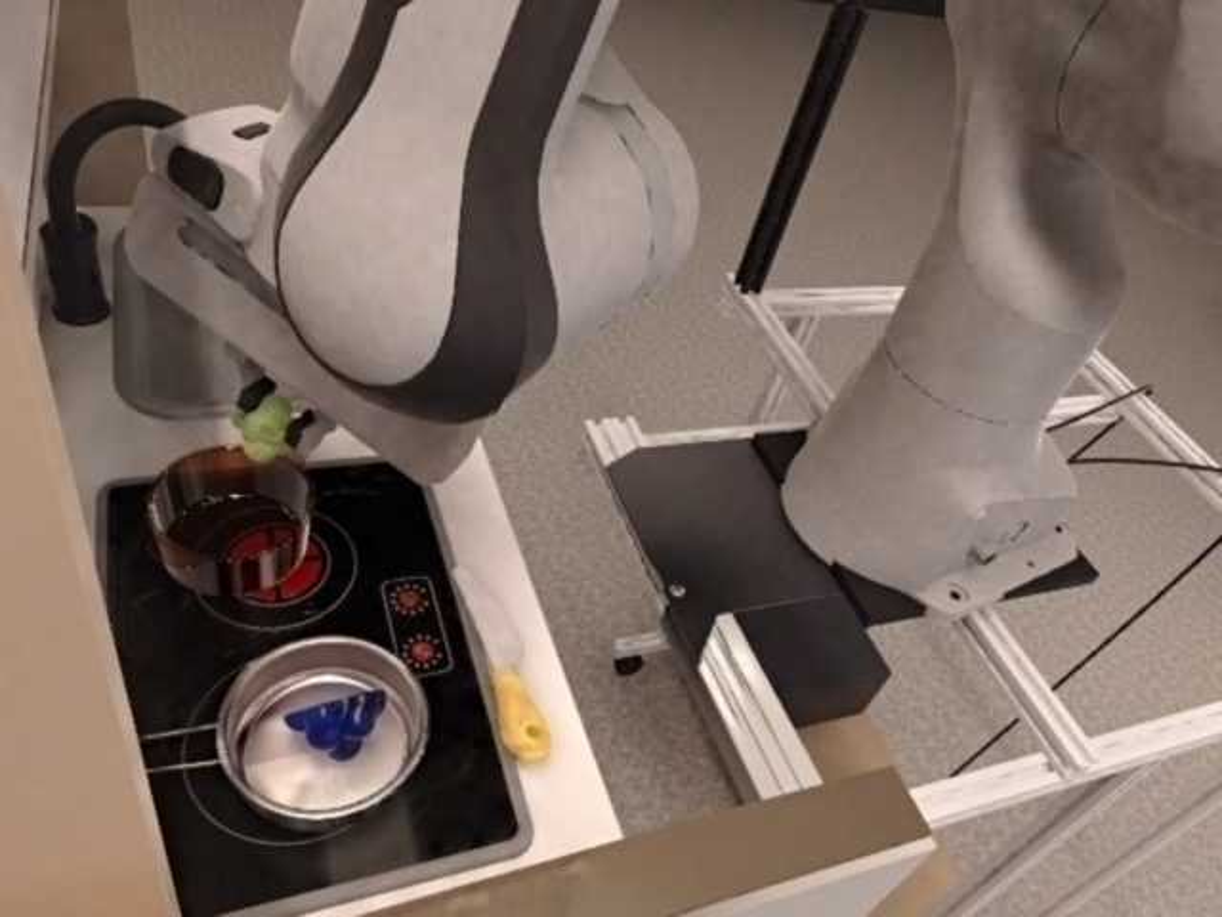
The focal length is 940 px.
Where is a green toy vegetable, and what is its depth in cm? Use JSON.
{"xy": [266, 428], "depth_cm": 50.5}
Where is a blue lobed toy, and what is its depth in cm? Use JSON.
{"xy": [329, 726], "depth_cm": 44.3}
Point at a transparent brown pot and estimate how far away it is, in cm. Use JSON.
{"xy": [210, 499], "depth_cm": 56.2}
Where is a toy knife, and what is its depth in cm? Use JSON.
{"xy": [503, 637], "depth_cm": 54.0}
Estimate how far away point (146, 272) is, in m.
0.47
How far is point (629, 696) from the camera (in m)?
1.34
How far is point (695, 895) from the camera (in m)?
0.32
